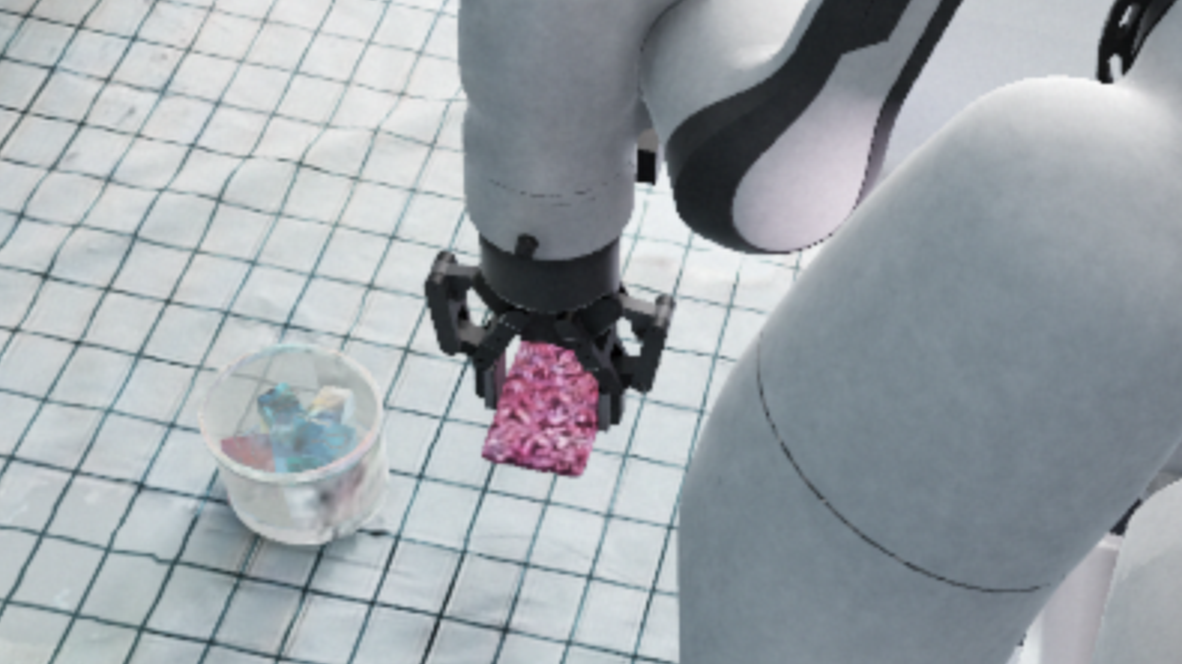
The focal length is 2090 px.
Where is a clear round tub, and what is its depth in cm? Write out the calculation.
Pixel: (264, 506)
Edge pixels: (233, 508), (388, 480)
Span in the image = √((388 − 233)² + (508 − 480)²) = 158 px
Actual span ≈ 8.8 cm
Depth = focal length × actual span ÷ span in the image = 2090 × 8.8 ÷ 158 = 116.4 cm
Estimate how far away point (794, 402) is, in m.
0.538
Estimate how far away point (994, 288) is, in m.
0.495
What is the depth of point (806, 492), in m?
0.539
